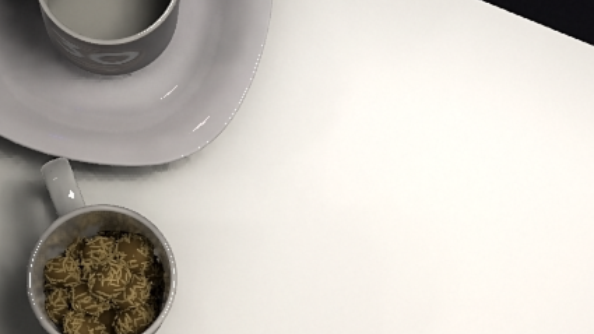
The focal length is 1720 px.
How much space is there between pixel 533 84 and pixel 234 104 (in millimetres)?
209

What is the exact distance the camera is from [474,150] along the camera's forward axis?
114.6 centimetres

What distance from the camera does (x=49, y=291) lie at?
3.538 ft

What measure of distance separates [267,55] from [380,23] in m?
0.080

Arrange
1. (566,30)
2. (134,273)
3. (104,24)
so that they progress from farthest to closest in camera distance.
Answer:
(566,30)
(104,24)
(134,273)

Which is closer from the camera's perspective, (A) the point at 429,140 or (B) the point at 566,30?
(A) the point at 429,140

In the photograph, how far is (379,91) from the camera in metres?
1.147

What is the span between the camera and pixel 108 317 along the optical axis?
1.067 metres

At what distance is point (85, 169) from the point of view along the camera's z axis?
44.11 inches

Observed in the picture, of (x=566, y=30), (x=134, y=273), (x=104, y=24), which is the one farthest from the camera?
(x=566, y=30)

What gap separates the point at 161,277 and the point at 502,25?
0.293 m

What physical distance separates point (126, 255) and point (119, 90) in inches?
5.18

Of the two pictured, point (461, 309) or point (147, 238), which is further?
point (461, 309)

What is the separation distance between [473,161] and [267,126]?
139 mm

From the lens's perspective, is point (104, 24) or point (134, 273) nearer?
point (134, 273)

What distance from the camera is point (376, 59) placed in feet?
3.773

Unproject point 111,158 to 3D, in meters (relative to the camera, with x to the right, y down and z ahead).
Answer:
(-0.117, -0.005, 1.085)

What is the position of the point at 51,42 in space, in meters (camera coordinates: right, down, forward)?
(-0.161, -0.081, 1.128)

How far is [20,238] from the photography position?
110.9 cm

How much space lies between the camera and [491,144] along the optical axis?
114.7cm

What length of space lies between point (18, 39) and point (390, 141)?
0.830 feet

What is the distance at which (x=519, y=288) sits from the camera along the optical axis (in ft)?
3.717

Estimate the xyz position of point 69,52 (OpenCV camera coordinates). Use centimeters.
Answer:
(-14.3, -7.2, 108.4)
